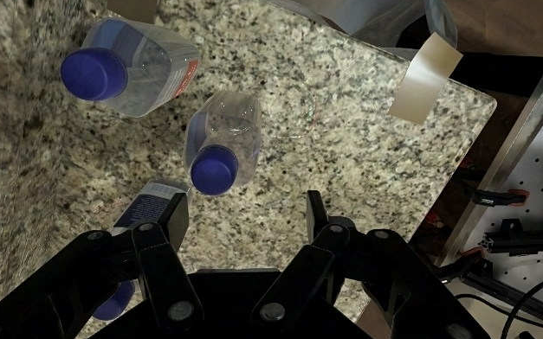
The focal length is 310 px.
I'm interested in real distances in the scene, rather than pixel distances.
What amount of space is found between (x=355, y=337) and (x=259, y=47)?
0.313 m

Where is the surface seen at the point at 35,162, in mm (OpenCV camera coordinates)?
(-256, -8, 327)

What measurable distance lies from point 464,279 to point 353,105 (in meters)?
0.385

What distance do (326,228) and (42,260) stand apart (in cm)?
46.1

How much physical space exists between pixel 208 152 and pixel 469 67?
75.5 centimetres

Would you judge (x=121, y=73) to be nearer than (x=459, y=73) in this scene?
Yes

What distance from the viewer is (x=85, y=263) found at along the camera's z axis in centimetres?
11.4

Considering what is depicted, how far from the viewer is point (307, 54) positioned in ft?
1.119

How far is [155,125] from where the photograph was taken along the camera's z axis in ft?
1.203

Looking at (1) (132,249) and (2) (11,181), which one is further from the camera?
(2) (11,181)

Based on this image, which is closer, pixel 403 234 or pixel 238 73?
pixel 238 73

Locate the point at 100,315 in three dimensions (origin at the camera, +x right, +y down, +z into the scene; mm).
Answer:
(-133, 113, 239)

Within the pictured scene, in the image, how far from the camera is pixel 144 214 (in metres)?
0.307

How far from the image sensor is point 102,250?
121mm

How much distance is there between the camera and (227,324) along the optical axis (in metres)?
0.087

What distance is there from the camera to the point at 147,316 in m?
0.090

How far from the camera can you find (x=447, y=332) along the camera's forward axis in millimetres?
83
